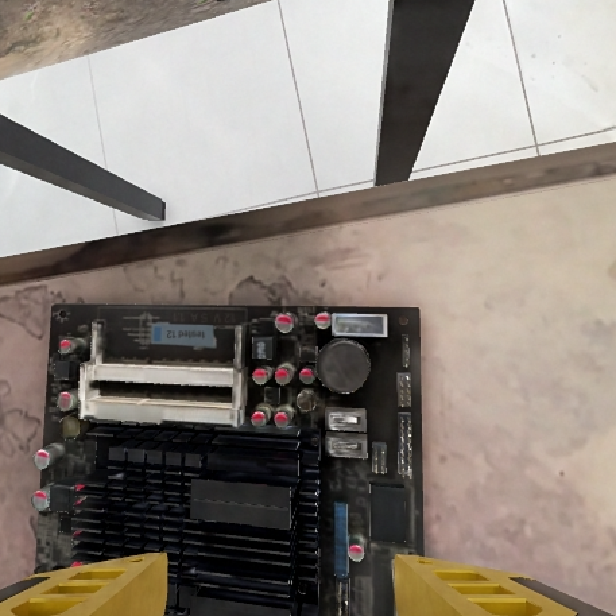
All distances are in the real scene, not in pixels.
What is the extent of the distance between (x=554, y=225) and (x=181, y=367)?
0.548 ft

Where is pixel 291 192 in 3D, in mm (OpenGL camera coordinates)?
(-35, 235, -800)

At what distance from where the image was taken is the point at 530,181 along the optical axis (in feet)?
0.554

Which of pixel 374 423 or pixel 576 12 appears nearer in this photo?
pixel 374 423

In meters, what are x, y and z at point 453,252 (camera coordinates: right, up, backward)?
(0.060, 0.024, -0.173)

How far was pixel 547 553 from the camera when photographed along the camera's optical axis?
17.1cm

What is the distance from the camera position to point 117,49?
31.76 inches

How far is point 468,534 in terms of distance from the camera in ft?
0.572

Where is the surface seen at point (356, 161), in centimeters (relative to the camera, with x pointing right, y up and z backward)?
(9.2, 29.0, -78.2)

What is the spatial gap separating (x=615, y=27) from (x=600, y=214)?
0.841m

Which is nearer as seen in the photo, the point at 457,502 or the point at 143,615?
the point at 143,615

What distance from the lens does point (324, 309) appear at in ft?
0.580

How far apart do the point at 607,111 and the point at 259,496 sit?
905mm

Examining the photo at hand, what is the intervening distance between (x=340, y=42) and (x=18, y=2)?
83.6 centimetres

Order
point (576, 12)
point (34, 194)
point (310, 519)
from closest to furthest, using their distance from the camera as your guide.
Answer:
point (310, 519)
point (576, 12)
point (34, 194)

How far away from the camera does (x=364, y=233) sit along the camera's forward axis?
6.99 inches

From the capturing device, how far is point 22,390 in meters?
0.199

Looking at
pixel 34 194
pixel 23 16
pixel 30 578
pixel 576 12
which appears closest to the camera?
pixel 30 578

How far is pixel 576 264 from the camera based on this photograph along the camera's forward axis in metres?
0.168

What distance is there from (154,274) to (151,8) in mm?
1009

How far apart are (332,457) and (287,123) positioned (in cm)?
75.0

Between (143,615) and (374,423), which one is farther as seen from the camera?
(374,423)

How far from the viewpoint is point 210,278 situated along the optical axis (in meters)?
0.186
